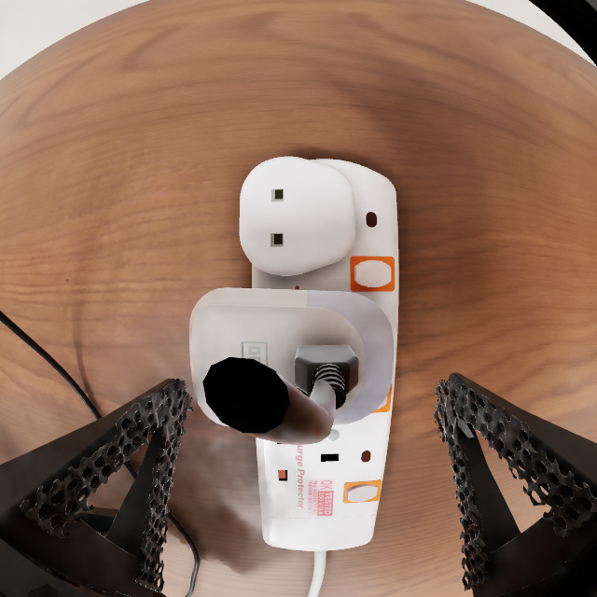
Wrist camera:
<question>From the camera, how far is the black charging cable seen at (x=246, y=405)? Measure in m. Digits only.</question>
<answer>0.020</answer>
<question>Let me know the depth of the usb plug seen at (x=307, y=357). Measure in m. Digits only.</question>
<answer>0.068</answer>
<question>Is the camera more than 0.08 meters away from the spot at (x=332, y=495)? (Y/N)</question>
<answer>Y</answer>
<question>Can you estimate how far the spot at (x=75, y=413) is from the spot at (x=459, y=272)? Measure in m. Digits only.</question>
<answer>0.264</answer>
<question>Does the spot at (x=459, y=272) lie beyond 0.2 meters of the camera? (Y/N)</question>
<answer>N</answer>
<question>For this image, determine the depth of the white rounded block seen at (x=294, y=208). Measure in m. Digits only.</question>
<answer>0.115</answer>
<question>What distance is there between the black charging cable seen at (x=246, y=405) and the white rounded block seen at (x=294, y=208)? Measure in m. Digits only.</question>
<answer>0.105</answer>
<question>Has the spot at (x=438, y=339) got more than 0.3 meters of space between it and the camera? (Y/N)</question>
<answer>N</answer>
